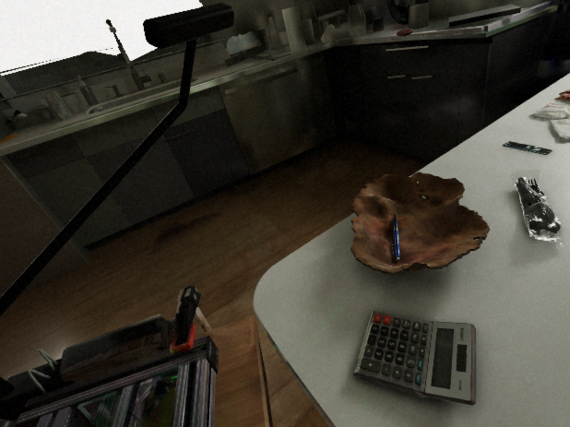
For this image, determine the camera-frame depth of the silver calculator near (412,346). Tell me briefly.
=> Close to 404 millimetres.
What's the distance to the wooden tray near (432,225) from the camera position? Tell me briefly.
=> Looks like 581 millimetres.
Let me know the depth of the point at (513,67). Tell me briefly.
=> It's 1475 millimetres away.
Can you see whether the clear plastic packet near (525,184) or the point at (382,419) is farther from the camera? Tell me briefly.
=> The clear plastic packet near (525,184) is more distant.
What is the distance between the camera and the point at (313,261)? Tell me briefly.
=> Approximately 614 millimetres.
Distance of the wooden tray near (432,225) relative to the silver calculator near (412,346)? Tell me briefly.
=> I'd say 264 millimetres.
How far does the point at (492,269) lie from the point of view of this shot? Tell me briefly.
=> Depth: 482 millimetres.
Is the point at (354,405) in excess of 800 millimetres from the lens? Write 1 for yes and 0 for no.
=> 0
